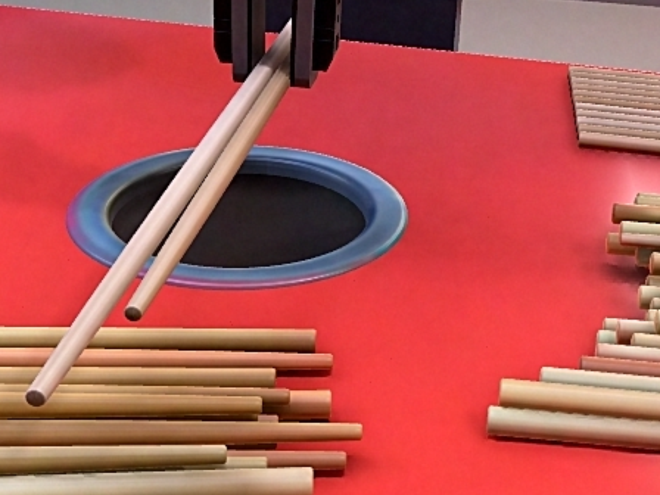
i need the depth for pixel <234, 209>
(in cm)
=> 44.2
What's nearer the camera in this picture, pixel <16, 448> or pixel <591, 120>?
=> pixel <16, 448>
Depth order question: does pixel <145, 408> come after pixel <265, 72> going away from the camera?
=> Nope
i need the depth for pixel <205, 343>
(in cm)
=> 33.5
